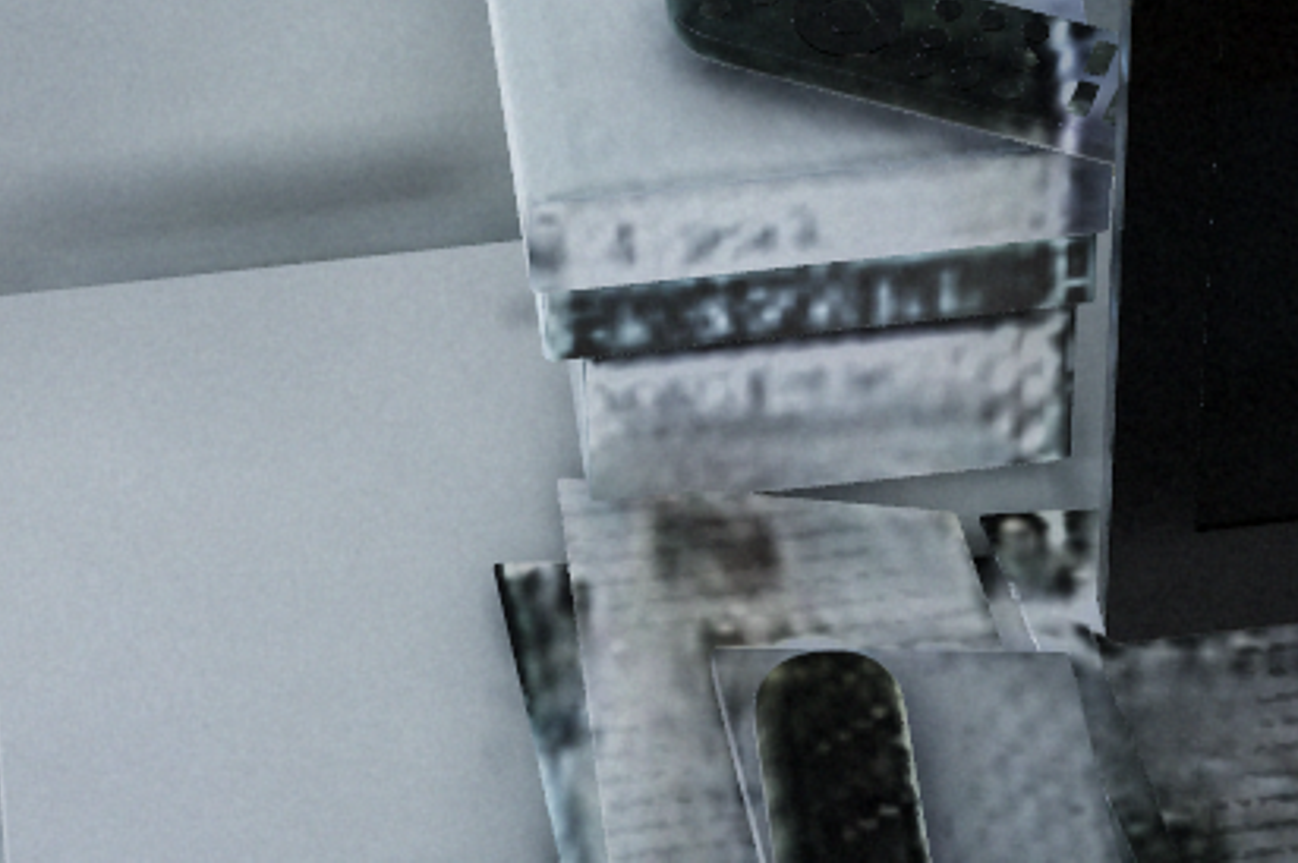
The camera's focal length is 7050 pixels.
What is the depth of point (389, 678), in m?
1.91
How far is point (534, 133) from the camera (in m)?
1.84
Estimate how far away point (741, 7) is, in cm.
184.9
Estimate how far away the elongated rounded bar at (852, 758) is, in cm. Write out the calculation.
Actual span ≈ 4.1 cm
Edge pixels: (759, 772), (913, 750)
Span in the image = sqrt((913 - 759)^2 + (772 - 750)^2) = 156 px
Distance from the camera = focal length * actual span / span in the image = 7050 * 4.1 / 156 = 185.3 cm
